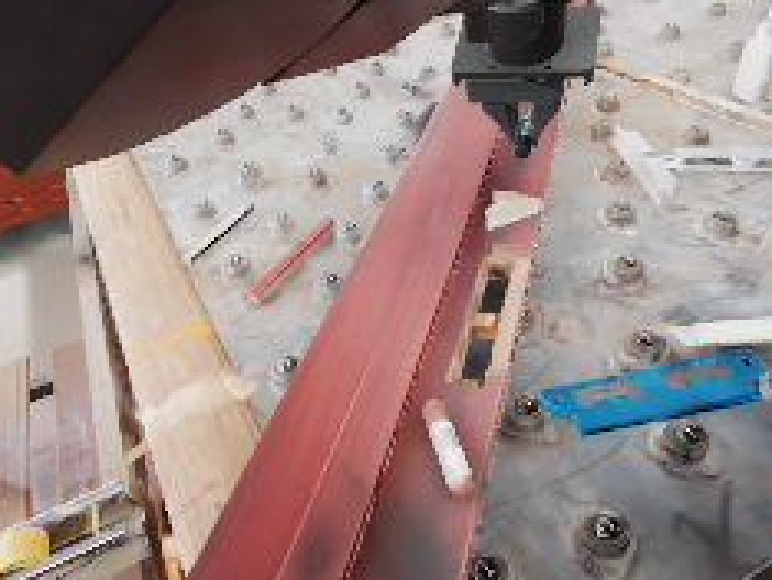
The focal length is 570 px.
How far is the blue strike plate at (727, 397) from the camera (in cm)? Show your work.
Real span ≈ 14.2 cm
Edge pixels: (549, 415), (768, 371)
Span in pixels = √((768 - 549)² + (415 - 371)²) = 223 px
Depth = focal length · real span / span in pixels = 570 · 14.2 / 223 = 36.3 cm
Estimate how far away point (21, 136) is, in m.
0.127
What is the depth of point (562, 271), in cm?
46.0
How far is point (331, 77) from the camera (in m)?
0.811
